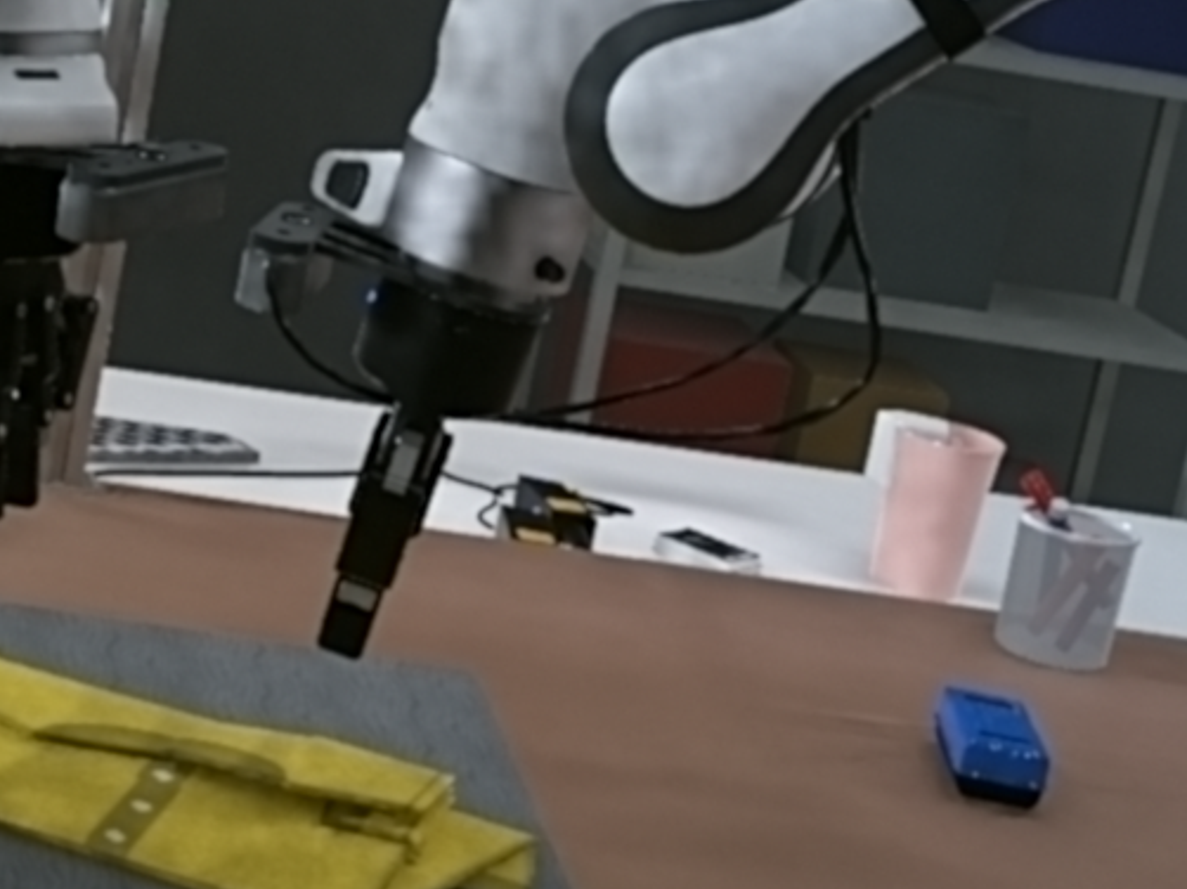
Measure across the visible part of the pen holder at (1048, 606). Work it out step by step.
Actual size ≈ 8.2 cm
Edge pixels: (1007, 572), (1122, 601)
Size in pixels = √((1122 - 1007)² + (601 - 572)²) = 119 px
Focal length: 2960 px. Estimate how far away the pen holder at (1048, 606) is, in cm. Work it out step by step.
Distance from the camera = focal length · actual size / size in pixels = 2960 · 8.2 / 119 = 204.0 cm
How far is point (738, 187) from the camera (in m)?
1.141
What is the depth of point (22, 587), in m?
1.918
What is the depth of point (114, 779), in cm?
135.8
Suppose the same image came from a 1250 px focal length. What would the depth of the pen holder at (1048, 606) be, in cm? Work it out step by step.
Distance from the camera = focal length · actual size / size in pixels = 1250 · 8.2 / 119 = 86.1 cm
